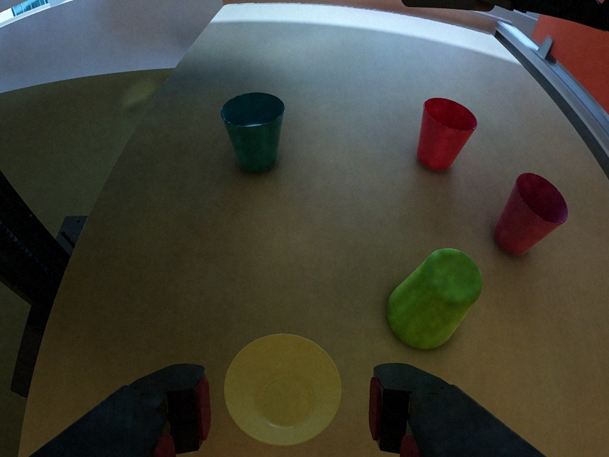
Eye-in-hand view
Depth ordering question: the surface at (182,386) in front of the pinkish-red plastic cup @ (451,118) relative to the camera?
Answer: Yes
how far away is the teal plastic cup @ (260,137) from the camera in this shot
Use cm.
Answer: The depth is 37 centimeters.
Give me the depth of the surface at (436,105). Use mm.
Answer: I'd estimate 417 millimeters.
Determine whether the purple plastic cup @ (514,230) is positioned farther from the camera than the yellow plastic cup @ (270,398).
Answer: Yes
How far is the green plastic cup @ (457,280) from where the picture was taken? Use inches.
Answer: Estimated at 10 inches.
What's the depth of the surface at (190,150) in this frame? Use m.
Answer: Maybe 0.45 meters.
